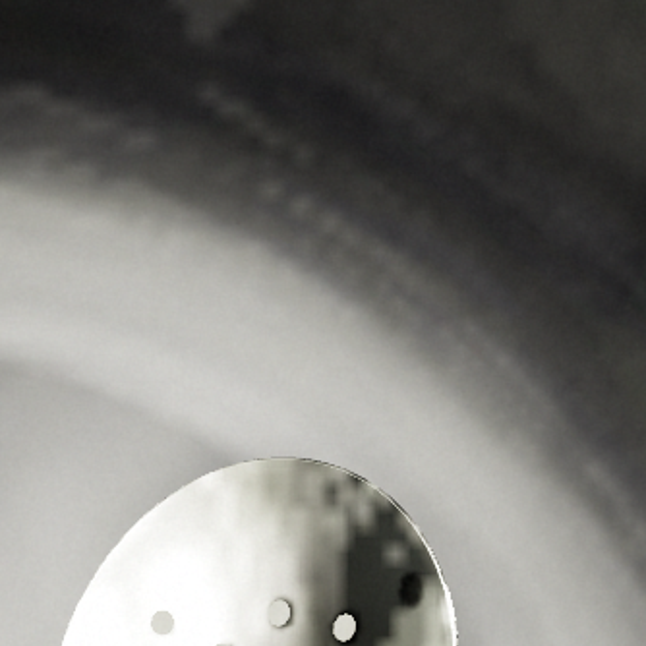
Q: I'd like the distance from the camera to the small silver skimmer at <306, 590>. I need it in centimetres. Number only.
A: 10.4
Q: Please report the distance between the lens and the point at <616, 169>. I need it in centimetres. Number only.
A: 9.3
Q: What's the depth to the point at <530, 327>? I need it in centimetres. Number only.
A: 11.3
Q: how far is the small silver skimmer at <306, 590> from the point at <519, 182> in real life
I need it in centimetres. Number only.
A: 5.2
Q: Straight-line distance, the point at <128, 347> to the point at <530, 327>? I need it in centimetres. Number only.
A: 5.6
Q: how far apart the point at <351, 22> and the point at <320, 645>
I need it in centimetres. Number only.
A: 6.9
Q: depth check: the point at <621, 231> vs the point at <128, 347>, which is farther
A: point at <128, 347>
